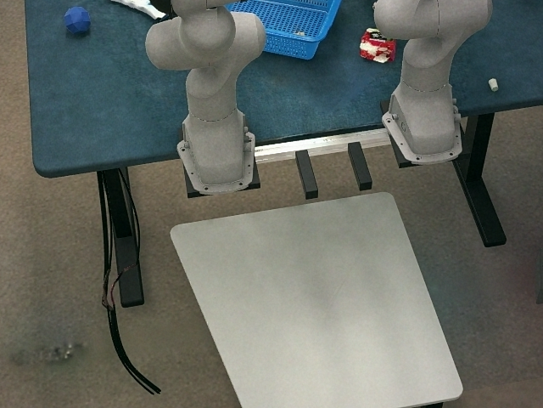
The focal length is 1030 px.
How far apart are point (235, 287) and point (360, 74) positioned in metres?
0.709

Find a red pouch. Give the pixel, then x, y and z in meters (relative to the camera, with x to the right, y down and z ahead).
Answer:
[370,50], at (0.252, -0.391, 2.638)

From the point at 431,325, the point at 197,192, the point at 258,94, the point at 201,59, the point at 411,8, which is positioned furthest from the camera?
the point at 431,325

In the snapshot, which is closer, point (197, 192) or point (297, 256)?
point (197, 192)

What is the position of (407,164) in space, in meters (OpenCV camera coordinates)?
(0.319, -0.093, 2.425)

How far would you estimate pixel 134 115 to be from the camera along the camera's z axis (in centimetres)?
255.5

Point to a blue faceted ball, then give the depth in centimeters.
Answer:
(78,22), 269.4 centimeters

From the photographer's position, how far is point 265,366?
274.7 cm

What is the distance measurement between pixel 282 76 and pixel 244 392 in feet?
2.705

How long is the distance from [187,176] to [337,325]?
683 mm

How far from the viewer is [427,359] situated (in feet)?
9.019

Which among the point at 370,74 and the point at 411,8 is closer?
the point at 411,8

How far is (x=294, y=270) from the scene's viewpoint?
293.4cm

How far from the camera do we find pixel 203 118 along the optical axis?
2.327 metres

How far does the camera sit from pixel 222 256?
2971 millimetres

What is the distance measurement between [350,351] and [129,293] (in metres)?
0.719

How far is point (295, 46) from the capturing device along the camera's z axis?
261.6 centimetres

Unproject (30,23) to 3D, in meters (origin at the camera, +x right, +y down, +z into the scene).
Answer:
(-0.645, -0.483, 2.771)

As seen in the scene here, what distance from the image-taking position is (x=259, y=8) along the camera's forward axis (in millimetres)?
2779
